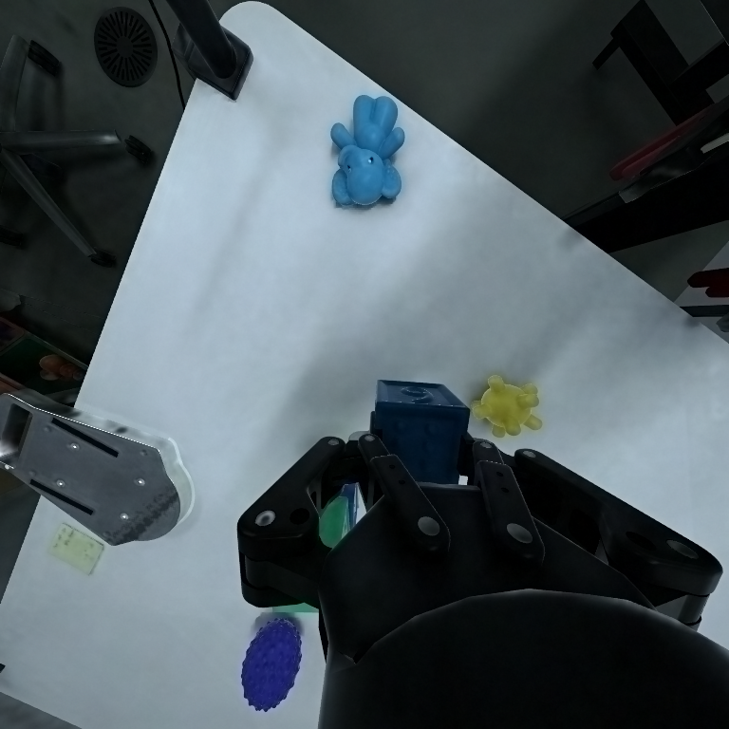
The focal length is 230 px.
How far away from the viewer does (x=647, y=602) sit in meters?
0.055

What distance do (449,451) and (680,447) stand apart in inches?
15.98

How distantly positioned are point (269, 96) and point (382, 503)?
1.272 feet

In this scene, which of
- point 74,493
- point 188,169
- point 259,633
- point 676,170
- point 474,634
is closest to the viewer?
point 474,634

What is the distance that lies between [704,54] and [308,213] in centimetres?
117.3

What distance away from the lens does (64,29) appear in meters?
0.758

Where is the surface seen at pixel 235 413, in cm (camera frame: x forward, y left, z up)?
(31.5, 17.9, -6.8)

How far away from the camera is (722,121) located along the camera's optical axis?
0.172 metres

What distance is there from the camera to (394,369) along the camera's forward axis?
29.4 centimetres

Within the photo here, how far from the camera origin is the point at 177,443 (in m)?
0.328

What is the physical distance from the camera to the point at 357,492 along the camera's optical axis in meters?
0.265

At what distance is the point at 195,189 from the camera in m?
0.262

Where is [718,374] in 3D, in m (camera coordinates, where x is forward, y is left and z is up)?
(0.280, -0.437, -0.012)

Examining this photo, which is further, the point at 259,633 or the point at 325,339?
the point at 259,633

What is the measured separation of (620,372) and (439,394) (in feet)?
0.967

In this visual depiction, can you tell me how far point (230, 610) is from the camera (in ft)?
1.269

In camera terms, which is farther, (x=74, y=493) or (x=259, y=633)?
(x=259, y=633)
